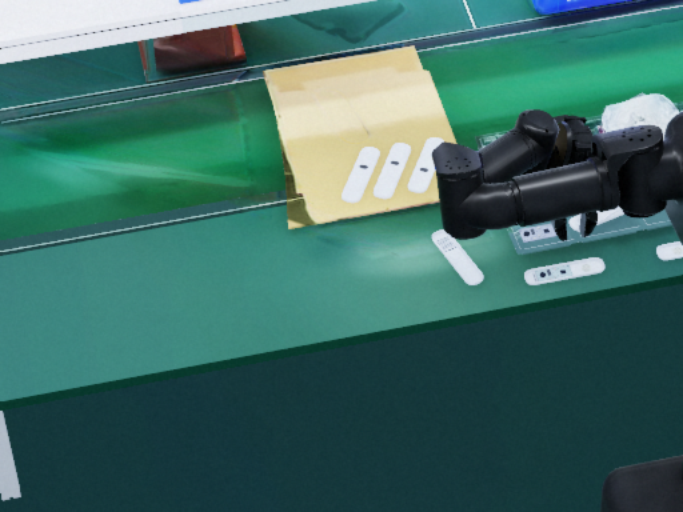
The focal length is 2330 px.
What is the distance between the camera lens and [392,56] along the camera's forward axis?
4.733 m

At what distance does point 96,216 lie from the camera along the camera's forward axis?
4.510 meters

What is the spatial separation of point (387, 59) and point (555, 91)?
346 millimetres

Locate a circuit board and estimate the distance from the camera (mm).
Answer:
(547,230), 4404 mm

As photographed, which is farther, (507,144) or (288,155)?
(288,155)

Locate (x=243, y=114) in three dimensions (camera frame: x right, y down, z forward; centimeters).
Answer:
(-19.7, -28.6, 469.4)

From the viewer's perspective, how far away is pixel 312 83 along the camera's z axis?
4687 millimetres

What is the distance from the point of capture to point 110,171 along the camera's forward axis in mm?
4595

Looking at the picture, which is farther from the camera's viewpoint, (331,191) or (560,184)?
(331,191)

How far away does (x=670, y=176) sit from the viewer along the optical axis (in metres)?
3.886

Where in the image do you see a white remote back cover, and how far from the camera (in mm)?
(403,151), 4535 mm

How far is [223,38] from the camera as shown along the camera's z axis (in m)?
4.712

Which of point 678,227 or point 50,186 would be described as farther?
point 50,186

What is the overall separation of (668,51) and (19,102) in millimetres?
1326

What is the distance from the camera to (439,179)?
387.6 cm

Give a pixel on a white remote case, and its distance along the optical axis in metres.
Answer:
(595, 266), 4.339 metres

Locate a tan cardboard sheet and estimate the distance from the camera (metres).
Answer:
(367,96), 4.654 metres

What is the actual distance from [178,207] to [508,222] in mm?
885

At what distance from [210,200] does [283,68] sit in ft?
1.180

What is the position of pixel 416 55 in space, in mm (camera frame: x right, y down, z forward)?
(153, -408, 4733)

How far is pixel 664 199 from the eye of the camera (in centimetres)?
391.7
